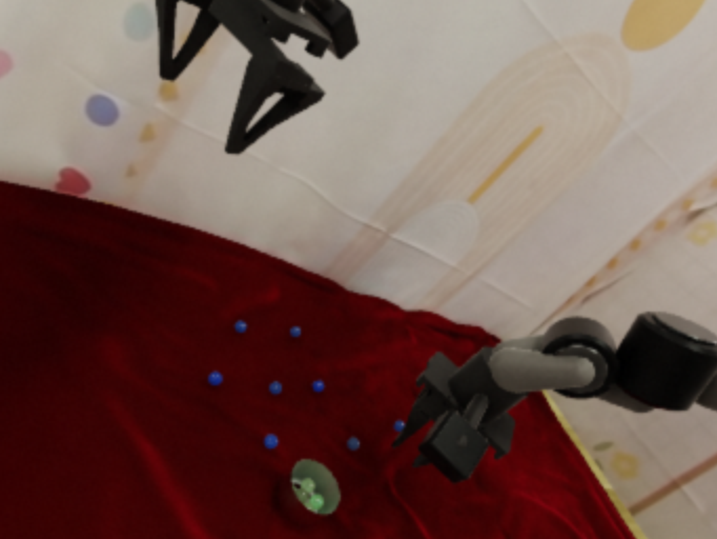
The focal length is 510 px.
The distance between the camera and the small tin @ [320, 474] comes out to 18.3 inches.
The photo places the spot at [495, 523] at a depth of 24.2 inches.
In terms of distance to the camera, between the spot at [15, 438] and the spot at [38, 352] the larger belongs to the spot at [38, 352].
In the depth comparison of the spot at [511, 361] and the spot at [526, 537], the closer one is the spot at [511, 361].
When the spot at [551, 340] and the spot at [95, 491] are compared by camera distance, the farther is the spot at [551, 340].
